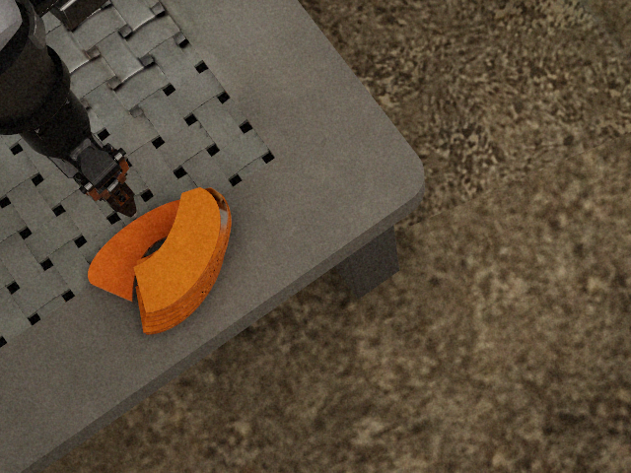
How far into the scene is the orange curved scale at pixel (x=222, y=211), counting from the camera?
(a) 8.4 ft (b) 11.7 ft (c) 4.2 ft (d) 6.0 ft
(c) 4.2 ft
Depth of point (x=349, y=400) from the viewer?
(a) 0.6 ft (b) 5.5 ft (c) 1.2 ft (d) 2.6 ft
(b) 5.5 ft
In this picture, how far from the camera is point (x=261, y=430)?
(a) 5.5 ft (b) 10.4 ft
(a) 5.5 ft
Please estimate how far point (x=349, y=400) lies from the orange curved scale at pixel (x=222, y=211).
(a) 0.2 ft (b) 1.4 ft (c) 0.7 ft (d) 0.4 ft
(b) 1.4 ft
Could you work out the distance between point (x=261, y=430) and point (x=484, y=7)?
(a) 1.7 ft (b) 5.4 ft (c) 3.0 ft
(a) 1.7 ft
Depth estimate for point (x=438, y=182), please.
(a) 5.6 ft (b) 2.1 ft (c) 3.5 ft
(a) 5.6 ft
